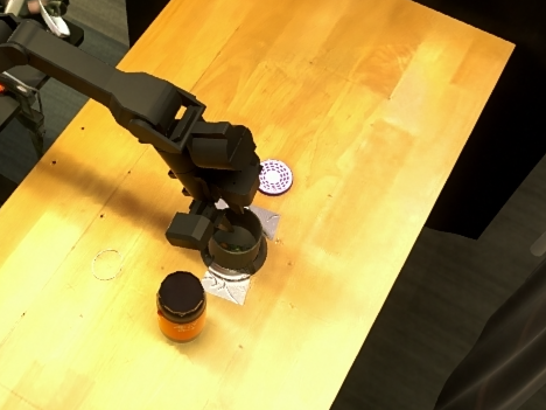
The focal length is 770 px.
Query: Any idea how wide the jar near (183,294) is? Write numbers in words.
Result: sixty-eight millimetres
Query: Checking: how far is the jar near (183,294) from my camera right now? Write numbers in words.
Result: one thousand forty-four millimetres
